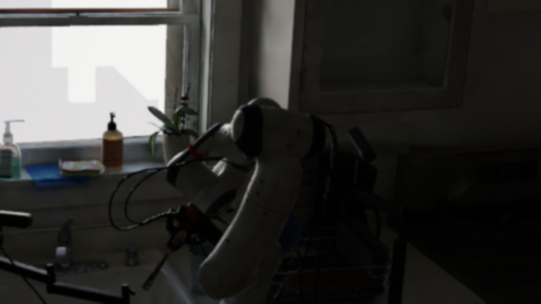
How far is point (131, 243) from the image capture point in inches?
124.39

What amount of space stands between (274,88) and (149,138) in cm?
44.8

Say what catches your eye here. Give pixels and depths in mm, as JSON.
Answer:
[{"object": "blue cloth", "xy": [42, 175], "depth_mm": 2985}, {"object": "window sash", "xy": [181, 19], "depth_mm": 3087}, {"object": "dish rack", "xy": [366, 263], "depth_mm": 2891}, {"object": "potted orchid", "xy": [171, 148], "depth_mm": 3100}, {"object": "sponge", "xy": [73, 168], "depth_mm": 3004}]

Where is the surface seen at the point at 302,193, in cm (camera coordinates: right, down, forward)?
(10.7, 13.9, 334.8)

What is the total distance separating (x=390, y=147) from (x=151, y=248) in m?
0.882

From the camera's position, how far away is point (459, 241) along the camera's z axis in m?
3.370

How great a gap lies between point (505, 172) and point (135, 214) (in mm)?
1303

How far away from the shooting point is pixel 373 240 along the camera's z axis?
298.9 cm

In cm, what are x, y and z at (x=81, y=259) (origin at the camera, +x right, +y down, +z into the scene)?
(-57.1, 32.5, 304.2)

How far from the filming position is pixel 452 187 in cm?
344.3

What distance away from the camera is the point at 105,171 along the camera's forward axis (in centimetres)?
306.3

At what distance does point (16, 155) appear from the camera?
2.924m

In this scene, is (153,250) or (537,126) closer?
(153,250)

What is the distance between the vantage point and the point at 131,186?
3096 mm

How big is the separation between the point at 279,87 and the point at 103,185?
626 millimetres

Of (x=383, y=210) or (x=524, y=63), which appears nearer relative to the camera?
(x=383, y=210)

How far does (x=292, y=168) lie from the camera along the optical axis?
7.098 ft

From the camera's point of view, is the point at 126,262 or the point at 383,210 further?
the point at 126,262
